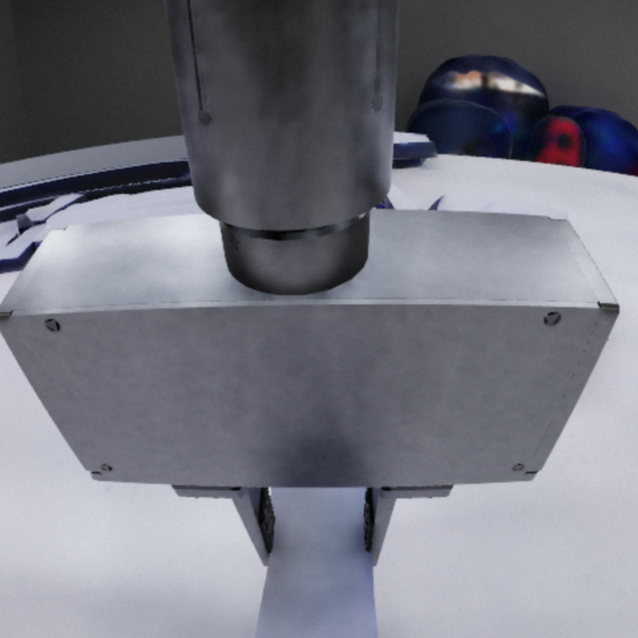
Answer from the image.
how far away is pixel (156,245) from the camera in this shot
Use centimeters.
14.1 centimeters
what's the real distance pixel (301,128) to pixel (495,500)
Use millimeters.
361 millimeters
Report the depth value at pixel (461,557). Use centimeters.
32.9 centimeters
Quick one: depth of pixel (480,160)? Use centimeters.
142.1 centimeters
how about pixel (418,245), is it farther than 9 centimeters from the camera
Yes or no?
yes
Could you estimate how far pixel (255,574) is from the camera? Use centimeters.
32.4 centimeters
